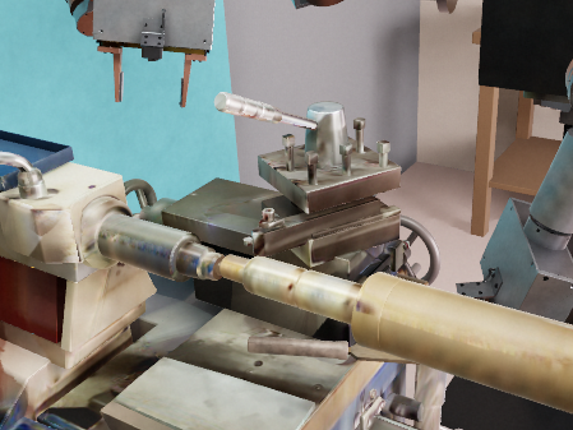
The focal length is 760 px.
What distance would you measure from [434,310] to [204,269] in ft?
0.799

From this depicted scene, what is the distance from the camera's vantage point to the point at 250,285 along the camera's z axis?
719 millimetres

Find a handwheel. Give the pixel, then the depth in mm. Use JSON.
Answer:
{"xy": [434, 257], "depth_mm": 1146}

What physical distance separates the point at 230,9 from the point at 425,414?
5.177 ft

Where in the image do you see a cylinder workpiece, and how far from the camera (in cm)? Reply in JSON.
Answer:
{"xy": [391, 326], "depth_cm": 62.8}

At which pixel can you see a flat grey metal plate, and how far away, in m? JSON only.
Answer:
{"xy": [206, 405], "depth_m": 0.801}

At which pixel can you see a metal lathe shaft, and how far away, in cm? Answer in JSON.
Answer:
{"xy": [328, 294], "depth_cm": 67.5}

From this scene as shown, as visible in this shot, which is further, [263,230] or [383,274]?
[263,230]

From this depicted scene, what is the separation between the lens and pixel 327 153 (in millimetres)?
837

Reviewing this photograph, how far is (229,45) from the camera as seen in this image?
7.494 feet

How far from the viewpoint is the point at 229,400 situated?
806 mm

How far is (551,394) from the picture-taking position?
565 millimetres

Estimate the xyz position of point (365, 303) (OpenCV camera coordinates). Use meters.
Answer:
(0.067, 0.074, 0.641)

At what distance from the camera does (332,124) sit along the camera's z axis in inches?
32.50

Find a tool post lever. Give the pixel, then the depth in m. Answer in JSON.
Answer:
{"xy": [322, 118], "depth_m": 0.823}

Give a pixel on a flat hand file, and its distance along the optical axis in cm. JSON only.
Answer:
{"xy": [290, 348], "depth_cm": 79.6}

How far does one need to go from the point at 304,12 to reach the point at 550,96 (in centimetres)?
161.3

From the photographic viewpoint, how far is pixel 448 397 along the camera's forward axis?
161.1cm

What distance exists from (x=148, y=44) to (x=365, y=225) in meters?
0.337

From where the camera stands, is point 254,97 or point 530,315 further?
point 254,97

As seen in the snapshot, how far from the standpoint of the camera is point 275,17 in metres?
2.453

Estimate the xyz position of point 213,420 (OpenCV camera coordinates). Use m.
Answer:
(-0.074, 0.210, 0.781)

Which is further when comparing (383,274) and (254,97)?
(254,97)
